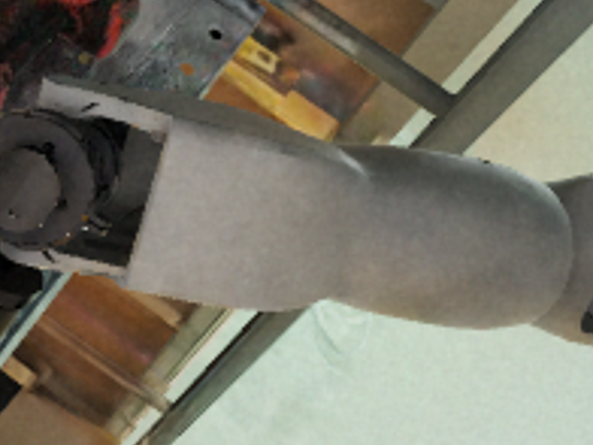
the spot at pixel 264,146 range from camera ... 48.1 cm
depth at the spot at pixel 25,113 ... 43.7 cm
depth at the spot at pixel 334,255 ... 52.5 cm
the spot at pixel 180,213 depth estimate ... 47.7 cm
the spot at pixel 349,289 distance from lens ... 54.6 cm
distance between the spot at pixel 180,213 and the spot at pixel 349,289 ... 11.7 cm
